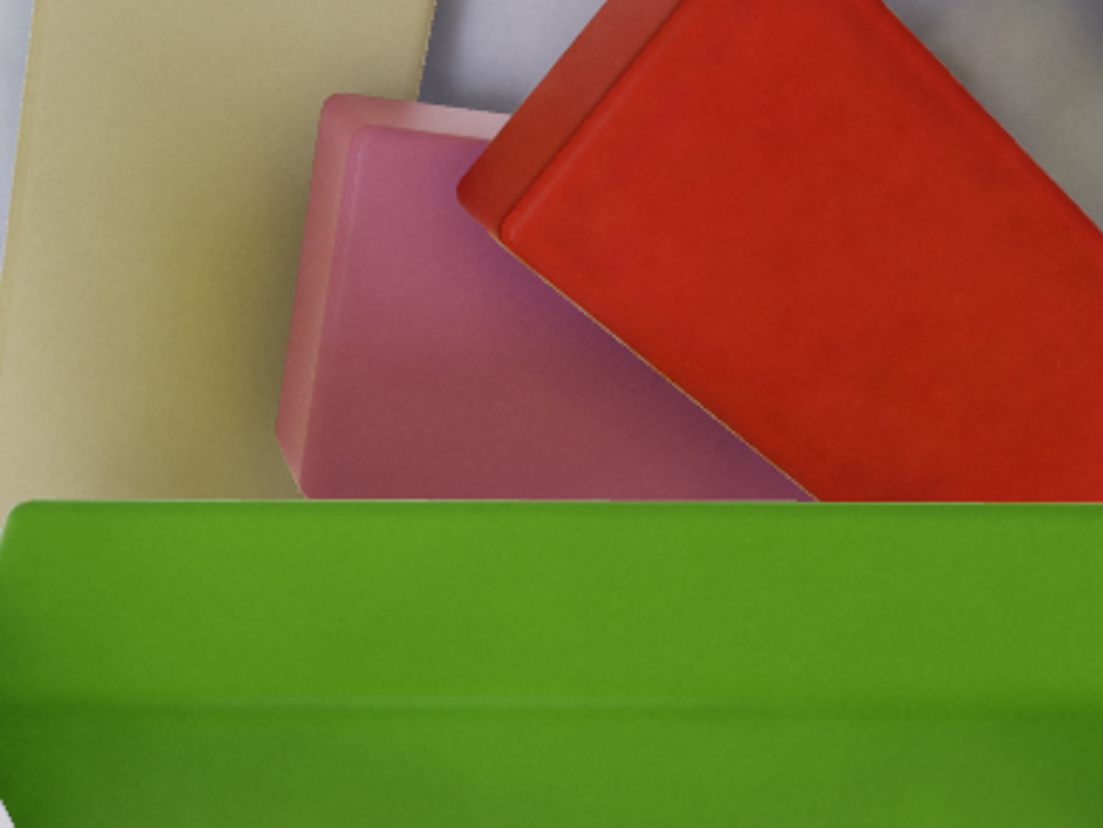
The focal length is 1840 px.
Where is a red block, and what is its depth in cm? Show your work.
Position in the image: (917, 301)
Endpoints: (730, 430), (992, 116)
Apparent size = √((992 − 730)² + (430 − 116)²) = 409 px
Real size ≈ 2.9 cm
Depth = focal length × real size / apparent size = 1840 × 2.9 / 409 = 13.0 cm
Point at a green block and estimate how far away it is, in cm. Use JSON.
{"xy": [1025, 792], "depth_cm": 9.2}
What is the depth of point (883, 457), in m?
0.138
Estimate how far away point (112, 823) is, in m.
0.094
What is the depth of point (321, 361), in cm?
13.4
